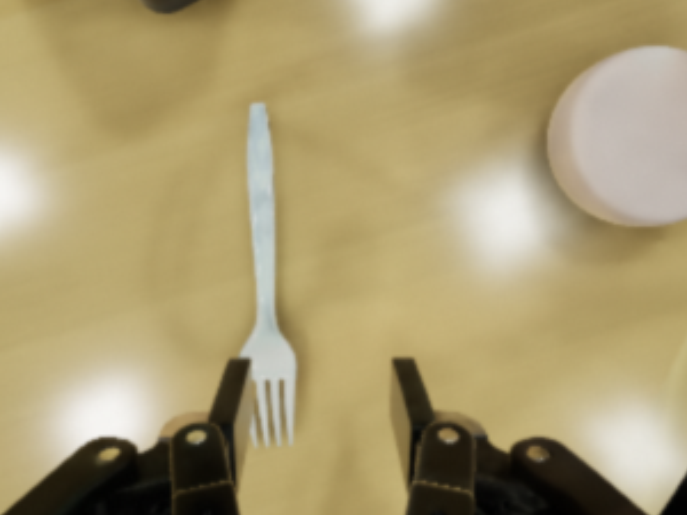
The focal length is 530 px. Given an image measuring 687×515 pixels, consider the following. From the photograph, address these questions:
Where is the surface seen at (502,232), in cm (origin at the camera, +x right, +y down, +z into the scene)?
(7.5, -1.2, 25.6)

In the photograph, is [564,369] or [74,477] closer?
[74,477]

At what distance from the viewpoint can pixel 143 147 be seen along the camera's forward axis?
9.63 inches

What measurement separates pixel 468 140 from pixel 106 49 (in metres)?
0.18

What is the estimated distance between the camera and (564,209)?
10.12 inches

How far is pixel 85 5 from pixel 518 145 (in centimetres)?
21.7

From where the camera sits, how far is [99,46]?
9.50 inches

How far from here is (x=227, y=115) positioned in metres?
0.25

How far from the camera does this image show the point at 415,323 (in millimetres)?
255

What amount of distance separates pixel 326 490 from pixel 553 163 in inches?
7.12

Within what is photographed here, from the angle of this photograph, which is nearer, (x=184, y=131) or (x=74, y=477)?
(x=74, y=477)

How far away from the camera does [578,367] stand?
26.0cm

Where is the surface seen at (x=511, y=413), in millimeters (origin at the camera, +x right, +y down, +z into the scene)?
(79, 72, 260)

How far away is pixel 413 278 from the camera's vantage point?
10.01 inches

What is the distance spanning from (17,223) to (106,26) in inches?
4.03

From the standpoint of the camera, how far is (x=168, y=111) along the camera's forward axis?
0.802 ft

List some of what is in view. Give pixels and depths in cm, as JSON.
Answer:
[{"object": "utensil", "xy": [269, 358], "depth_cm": 23.6}]
